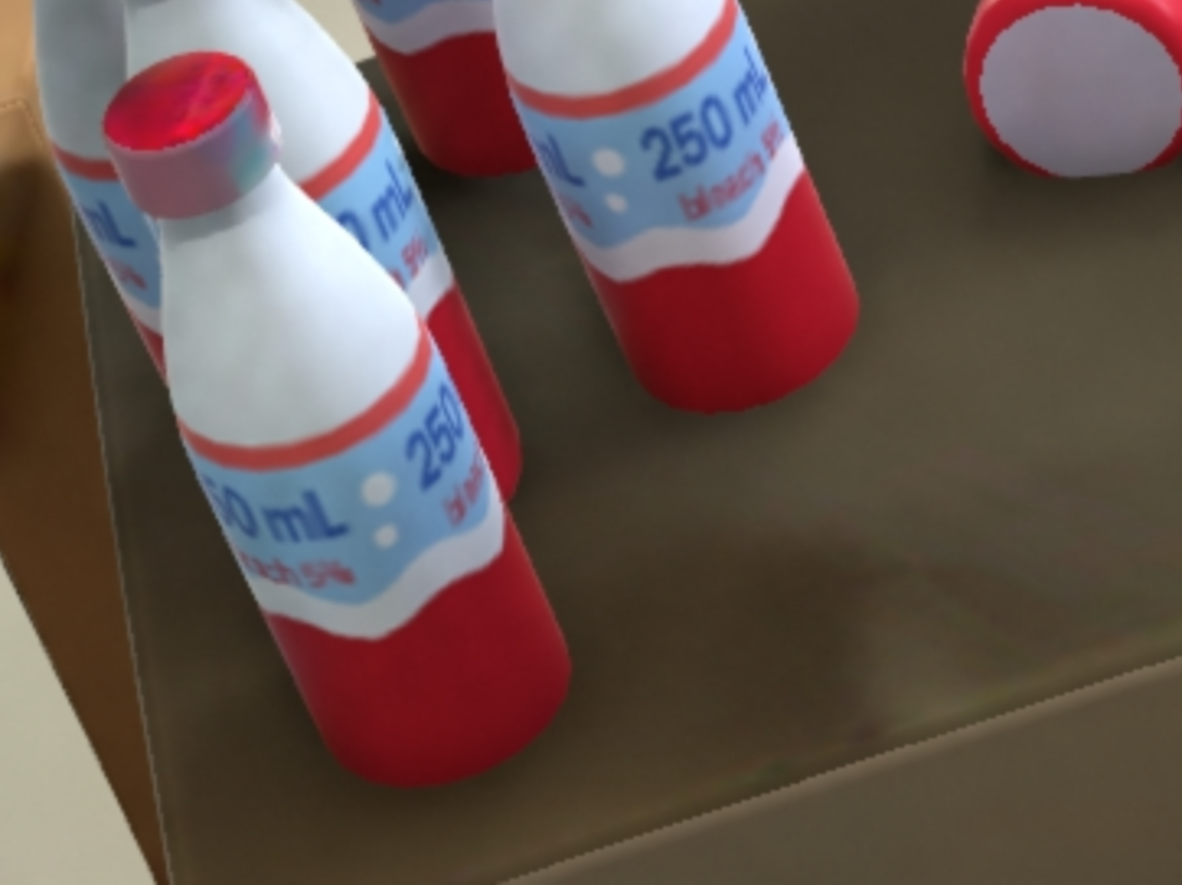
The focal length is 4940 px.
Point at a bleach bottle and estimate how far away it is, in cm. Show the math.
Position in the image: (612, 93)
Edges: (516, 113), (745, 19)
Size in pixels = √((745 − 516)² + (113 − 19)²) = 248 px
True size ≈ 4.4 cm
Distance = focal length × true size ÷ size in pixels = 4940 × 4.4 ÷ 248 = 87.6 cm
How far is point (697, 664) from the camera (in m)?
0.831
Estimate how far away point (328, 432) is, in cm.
78.7
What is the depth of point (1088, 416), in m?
0.853
